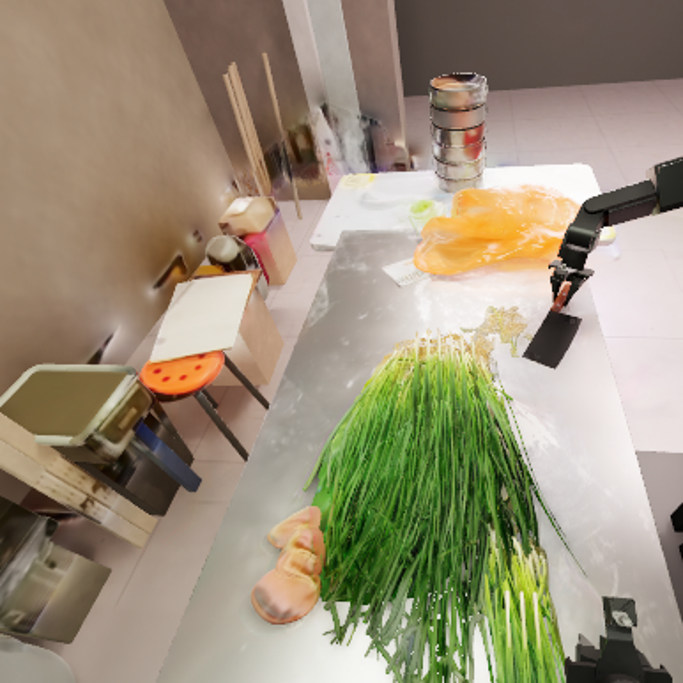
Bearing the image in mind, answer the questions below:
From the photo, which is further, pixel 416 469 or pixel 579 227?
pixel 579 227

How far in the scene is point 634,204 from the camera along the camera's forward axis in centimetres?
84.8

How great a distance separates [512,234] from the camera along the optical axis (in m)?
1.155

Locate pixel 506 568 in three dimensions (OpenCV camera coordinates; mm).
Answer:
(273, 373, 601)

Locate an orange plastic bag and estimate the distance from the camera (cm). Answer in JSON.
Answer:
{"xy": [512, 220], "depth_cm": 113.4}

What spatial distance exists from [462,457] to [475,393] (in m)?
0.139

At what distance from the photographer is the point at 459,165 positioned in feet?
5.227

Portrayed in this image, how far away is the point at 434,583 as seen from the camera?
0.601 metres

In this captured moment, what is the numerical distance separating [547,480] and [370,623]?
399 mm

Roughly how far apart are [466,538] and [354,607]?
21.3cm

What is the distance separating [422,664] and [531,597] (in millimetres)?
196

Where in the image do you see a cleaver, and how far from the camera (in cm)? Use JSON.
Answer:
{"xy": [549, 335], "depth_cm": 94.4}

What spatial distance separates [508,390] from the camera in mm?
872

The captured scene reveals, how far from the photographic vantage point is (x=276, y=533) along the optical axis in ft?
2.487

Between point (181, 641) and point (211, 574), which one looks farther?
point (211, 574)

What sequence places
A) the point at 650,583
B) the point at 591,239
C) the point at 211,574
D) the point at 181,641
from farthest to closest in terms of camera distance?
the point at 591,239 > the point at 211,574 > the point at 181,641 > the point at 650,583

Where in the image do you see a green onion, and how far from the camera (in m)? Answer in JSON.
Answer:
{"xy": [542, 676], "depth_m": 0.483}

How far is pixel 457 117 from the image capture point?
148.9cm

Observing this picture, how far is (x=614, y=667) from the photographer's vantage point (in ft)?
1.107

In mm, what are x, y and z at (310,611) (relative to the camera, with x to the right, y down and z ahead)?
(-44, 444, 661)
